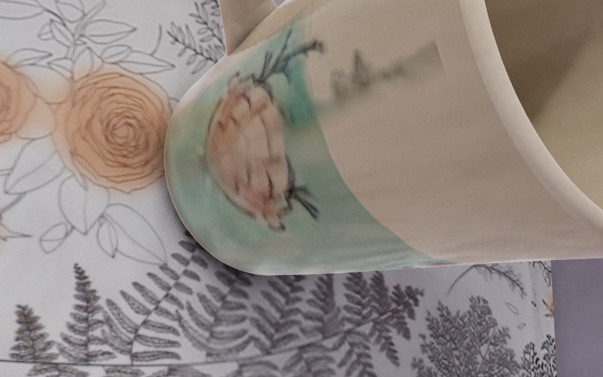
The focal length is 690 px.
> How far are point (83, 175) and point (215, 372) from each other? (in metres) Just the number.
0.075
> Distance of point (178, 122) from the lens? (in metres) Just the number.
0.215
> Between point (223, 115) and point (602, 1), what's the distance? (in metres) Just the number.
0.102
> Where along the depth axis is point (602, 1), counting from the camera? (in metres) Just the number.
0.177
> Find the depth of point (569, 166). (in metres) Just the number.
0.183
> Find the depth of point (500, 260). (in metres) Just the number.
0.151
